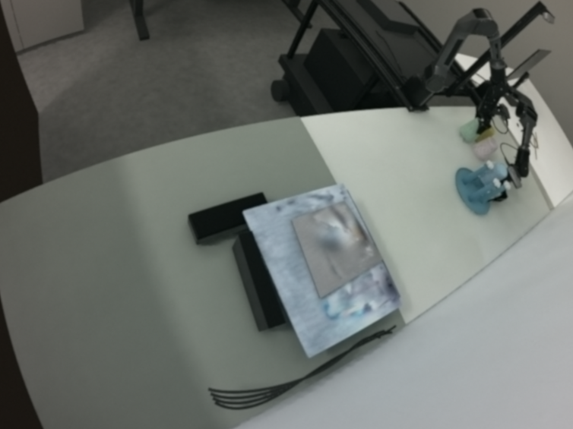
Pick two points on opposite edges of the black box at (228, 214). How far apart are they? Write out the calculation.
Real size ≈ 6.2 cm
Opposite edges: (224, 202), (234, 232)
Size in pixels = √((234 - 224)² + (232 - 202)²) = 32 px
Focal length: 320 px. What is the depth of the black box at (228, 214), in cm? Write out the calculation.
Depth = focal length × real size / size in pixels = 320 × 6.2 / 32 = 62.0 cm
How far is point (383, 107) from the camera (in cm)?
148.6
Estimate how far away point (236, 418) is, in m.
0.542
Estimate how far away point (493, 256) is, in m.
0.947
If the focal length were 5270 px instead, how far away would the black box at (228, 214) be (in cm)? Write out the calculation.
Depth = focal length × real size / size in pixels = 5270 × 6.2 / 32 = 1021.1 cm
